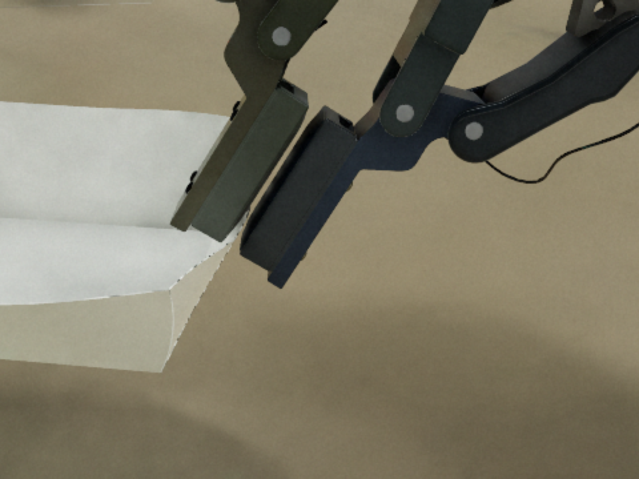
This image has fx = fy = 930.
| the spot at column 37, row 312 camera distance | 0.22 metres |
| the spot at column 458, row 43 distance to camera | 0.23 metres |
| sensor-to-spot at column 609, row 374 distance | 0.35 metres |
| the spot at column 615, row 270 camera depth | 0.41 metres |
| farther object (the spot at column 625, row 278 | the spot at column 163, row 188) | the spot at column 625, row 278 |
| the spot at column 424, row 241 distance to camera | 0.43 metres |
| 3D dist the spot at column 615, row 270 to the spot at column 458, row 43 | 0.21 metres |
